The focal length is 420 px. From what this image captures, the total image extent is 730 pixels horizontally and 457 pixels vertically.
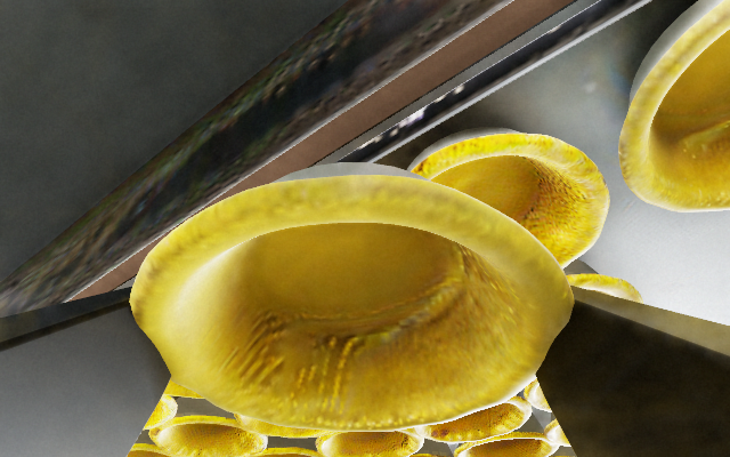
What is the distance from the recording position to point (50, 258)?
0.519 ft

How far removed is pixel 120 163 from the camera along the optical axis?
13.3 cm

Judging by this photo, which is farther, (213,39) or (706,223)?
(706,223)

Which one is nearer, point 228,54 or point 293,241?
point 293,241

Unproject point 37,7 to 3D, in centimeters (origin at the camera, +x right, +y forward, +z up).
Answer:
(-7.9, 10.2, 5.3)

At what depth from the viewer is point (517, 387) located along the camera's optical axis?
0.073 metres

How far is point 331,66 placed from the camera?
0.099 metres

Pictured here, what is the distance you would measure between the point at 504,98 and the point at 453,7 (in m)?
0.036

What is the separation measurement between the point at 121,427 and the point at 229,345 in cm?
2.2

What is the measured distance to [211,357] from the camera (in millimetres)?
73

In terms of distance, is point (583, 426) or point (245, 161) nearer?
point (583, 426)

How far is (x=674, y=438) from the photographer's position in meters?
0.042

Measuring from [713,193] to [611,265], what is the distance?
0.181 ft

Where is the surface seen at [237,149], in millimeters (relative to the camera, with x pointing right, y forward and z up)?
(-33, 108, 20)

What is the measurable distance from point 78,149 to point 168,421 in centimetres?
14.1

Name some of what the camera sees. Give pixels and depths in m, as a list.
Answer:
- yellow tart shell (288, 323): 0.086 m

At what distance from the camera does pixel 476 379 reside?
7.7cm

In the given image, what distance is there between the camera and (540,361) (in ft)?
0.217
